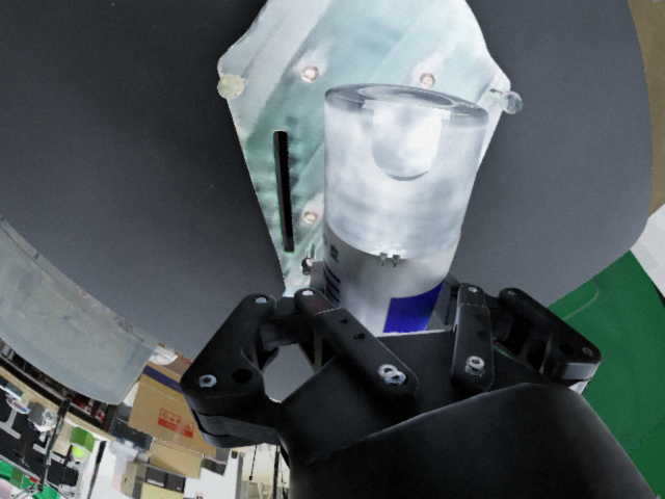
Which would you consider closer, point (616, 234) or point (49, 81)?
point (49, 81)

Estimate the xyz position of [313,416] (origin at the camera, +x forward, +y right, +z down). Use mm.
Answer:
(64, -5, 40)

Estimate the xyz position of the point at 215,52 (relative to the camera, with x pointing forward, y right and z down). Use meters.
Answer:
(0.155, -0.077, -0.130)

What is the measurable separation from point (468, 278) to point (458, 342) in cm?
23.8

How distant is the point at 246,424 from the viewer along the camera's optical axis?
0.221 feet

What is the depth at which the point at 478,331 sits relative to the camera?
8.6 centimetres

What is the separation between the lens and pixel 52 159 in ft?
0.610

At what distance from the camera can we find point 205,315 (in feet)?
1.072

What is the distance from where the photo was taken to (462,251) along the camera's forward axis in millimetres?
270

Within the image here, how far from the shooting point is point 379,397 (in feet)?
0.220

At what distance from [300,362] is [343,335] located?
34.0 cm

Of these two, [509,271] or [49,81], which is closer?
[49,81]

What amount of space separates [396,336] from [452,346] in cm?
1.9

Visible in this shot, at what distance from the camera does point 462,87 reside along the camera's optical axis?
0.502 feet

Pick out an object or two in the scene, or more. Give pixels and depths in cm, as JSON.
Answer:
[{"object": "translucent lid", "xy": [380, 157], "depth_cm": 9.1}]

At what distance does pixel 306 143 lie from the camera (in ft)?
0.590

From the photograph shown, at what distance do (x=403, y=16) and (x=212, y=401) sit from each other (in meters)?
0.195

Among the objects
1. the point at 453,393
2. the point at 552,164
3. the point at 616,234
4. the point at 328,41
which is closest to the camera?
the point at 453,393
